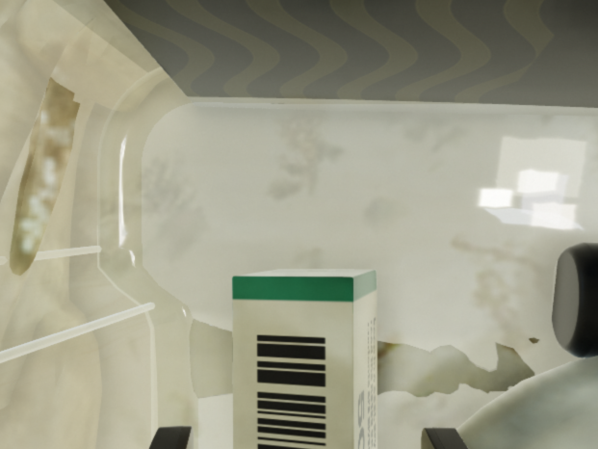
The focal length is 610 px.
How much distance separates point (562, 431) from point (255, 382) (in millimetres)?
75

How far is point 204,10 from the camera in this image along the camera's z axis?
12.7 cm

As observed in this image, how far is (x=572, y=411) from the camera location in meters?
0.146

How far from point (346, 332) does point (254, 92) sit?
3.00 inches

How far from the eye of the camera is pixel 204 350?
0.196 metres

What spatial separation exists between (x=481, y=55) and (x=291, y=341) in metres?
0.081

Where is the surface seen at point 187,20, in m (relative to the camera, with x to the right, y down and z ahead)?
(-0.024, -0.044, 0.133)

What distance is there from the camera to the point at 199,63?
0.518 feet

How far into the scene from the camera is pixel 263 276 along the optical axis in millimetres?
155

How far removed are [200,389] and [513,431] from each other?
98 millimetres

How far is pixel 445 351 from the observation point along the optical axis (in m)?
0.187

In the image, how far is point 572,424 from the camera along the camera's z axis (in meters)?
0.146

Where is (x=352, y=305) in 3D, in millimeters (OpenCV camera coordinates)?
(13, 20, 148)

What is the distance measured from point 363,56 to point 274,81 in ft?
0.100

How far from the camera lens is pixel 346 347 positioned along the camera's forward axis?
0.148 m

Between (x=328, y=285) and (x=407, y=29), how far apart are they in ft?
0.199

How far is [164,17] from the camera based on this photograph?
0.433 feet

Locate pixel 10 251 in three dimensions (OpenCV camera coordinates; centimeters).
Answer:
(-7.1, 0.7, 14.7)
